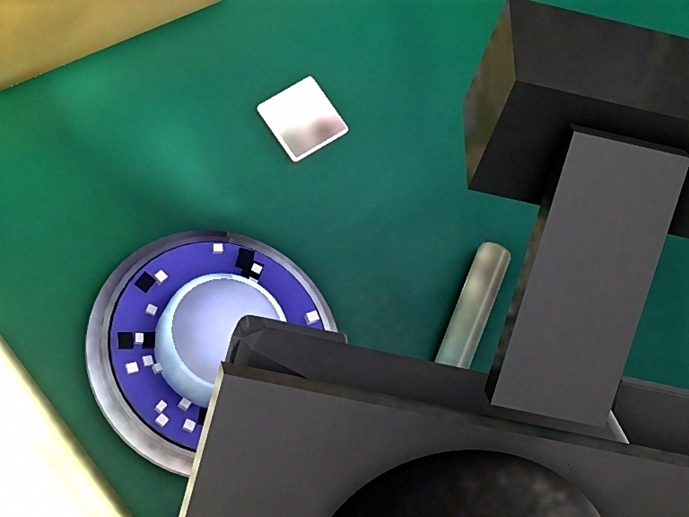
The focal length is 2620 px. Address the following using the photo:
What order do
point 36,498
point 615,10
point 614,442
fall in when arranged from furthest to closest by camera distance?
point 615,10 > point 36,498 > point 614,442

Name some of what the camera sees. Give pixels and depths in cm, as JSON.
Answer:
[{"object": "long thin rod", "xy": [492, 270], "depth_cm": 64.9}]

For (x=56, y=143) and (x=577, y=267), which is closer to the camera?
(x=577, y=267)

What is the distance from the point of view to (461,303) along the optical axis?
0.646m

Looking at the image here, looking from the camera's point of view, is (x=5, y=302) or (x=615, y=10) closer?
(x=5, y=302)

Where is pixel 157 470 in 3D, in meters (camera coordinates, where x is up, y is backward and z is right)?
(-0.050, -0.619, -0.044)

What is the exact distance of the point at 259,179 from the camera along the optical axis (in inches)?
25.63

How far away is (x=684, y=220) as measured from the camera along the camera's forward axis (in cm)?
43.4

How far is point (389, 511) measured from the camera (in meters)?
0.434

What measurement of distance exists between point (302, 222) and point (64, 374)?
0.073 meters

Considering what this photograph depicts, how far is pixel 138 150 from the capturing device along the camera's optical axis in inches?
25.40

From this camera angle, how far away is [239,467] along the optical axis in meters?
0.443

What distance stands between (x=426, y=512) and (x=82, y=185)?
0.761 ft

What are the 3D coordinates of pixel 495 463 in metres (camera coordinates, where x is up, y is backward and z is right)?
(-0.035, -0.443, 0.026)

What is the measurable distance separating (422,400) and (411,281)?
0.192 metres

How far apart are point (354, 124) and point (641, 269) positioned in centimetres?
24.6

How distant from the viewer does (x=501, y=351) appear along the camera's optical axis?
429mm

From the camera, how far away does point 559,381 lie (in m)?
0.430
